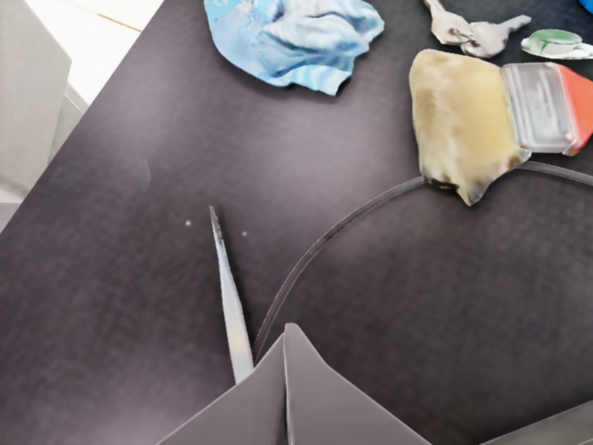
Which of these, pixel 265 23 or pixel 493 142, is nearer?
pixel 493 142

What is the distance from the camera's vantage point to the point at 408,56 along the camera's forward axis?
21.2 cm

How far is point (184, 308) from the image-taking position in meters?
0.174

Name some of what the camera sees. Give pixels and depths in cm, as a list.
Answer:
- keys [444,25]: 21.1 cm
- paint brush [490,110]: 18.4 cm
- tweezers [241,371]: 16.2 cm

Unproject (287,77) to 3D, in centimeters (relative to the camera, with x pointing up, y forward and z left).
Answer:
(7.3, 19.8, 0.4)

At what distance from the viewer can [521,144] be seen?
0.184m

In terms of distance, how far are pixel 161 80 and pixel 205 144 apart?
0.148 feet

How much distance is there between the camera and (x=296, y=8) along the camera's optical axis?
0.206 metres

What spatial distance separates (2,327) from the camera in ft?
0.566

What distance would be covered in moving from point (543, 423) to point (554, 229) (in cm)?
8.4

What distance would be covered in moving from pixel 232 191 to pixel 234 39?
3.15 inches

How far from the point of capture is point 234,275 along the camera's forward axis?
178 millimetres

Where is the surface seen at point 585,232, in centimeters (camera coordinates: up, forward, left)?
(-0.5, 18.3, -13.4)

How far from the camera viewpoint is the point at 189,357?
0.169 metres

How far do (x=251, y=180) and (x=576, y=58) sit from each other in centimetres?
18.0

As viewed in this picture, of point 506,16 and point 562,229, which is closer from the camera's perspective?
point 562,229

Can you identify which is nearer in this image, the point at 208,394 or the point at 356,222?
the point at 208,394

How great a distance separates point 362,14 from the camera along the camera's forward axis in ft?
0.701
